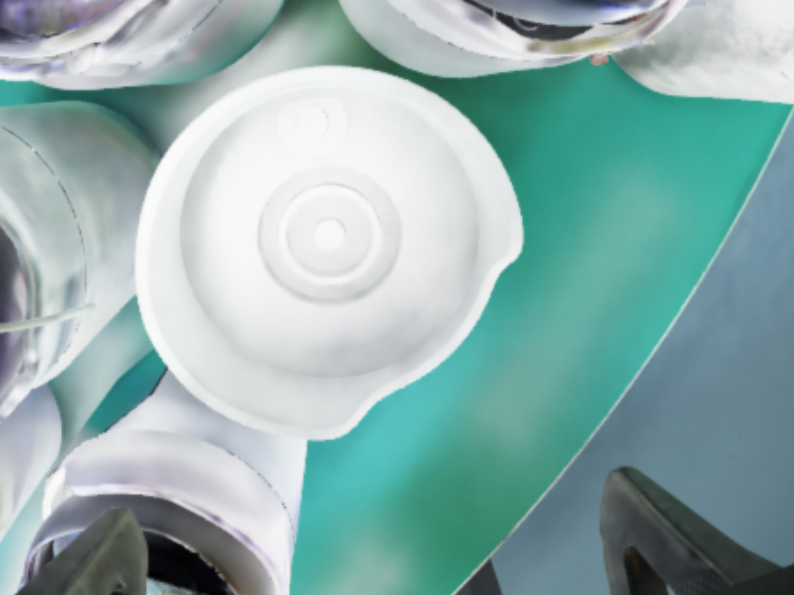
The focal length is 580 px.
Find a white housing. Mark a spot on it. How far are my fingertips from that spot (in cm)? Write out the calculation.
Where the fingertips would meet: at (373, 518), depth ≈ 10.4 cm
White housing: at (314, 248), depth ≈ 15.7 cm
Forward = object depth - fingertip depth = 15.7 - 10.4 = 5.3 cm
Right of the fingertips ≈ -1.2 cm
Down from the fingertips ≈ -5.6 cm
Distance = √(forward² + right² + down²) = √(5.3² + (-1.2)² + (-5.6)²) = 7.8 cm
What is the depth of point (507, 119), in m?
0.220
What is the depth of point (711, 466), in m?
1.204
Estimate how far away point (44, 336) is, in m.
0.126
